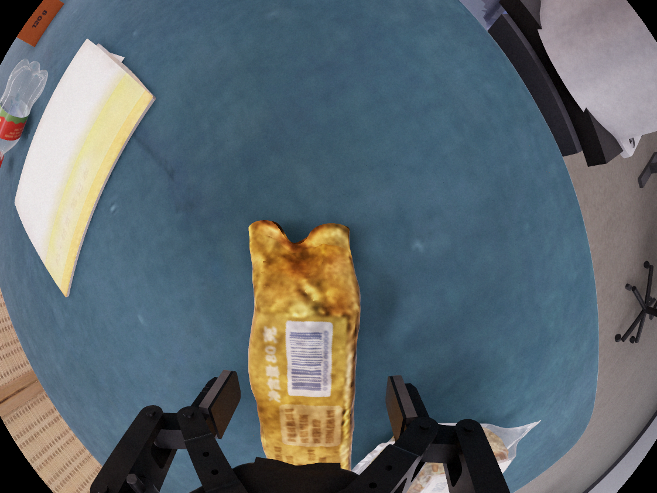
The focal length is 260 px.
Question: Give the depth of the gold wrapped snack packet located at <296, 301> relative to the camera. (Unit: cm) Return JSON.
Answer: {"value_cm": 10.6}

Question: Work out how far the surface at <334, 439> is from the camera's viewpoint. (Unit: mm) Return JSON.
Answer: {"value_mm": 109}

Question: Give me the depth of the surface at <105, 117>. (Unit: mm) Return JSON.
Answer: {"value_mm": 135}

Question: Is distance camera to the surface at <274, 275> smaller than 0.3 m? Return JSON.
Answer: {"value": true}

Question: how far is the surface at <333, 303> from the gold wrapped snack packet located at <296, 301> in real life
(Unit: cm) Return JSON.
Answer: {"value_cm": 1.5}

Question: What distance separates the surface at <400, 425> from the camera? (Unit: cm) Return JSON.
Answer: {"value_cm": 9.5}

